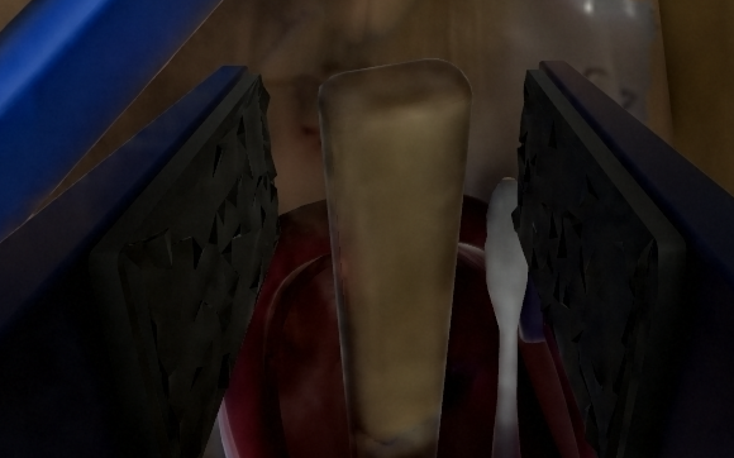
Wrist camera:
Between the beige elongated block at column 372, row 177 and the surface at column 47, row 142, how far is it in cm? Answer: approx. 7.1 cm
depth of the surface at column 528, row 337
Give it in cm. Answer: approx. 12.9 cm
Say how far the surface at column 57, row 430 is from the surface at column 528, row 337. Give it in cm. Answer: approx. 10.4 cm
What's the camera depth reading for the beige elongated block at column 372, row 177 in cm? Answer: approx. 8.8 cm
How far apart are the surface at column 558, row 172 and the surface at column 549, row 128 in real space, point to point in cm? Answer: approx. 0.6 cm
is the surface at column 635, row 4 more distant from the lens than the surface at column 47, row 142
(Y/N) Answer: Y
